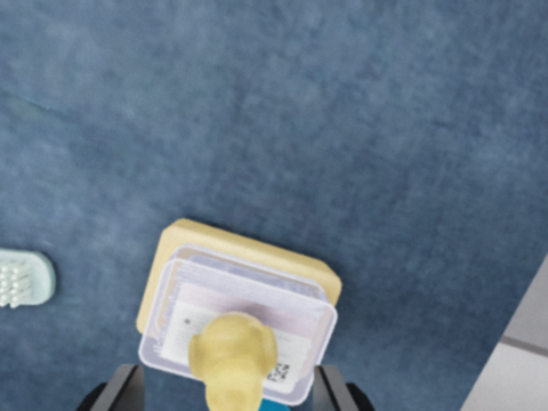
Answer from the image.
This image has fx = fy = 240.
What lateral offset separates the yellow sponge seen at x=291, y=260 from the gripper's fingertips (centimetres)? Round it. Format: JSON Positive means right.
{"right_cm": 3}
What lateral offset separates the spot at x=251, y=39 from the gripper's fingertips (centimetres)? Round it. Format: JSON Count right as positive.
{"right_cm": 1}
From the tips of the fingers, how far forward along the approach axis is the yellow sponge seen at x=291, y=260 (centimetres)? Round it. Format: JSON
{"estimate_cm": 6}
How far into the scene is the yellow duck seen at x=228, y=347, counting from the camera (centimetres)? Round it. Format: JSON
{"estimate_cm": 10}
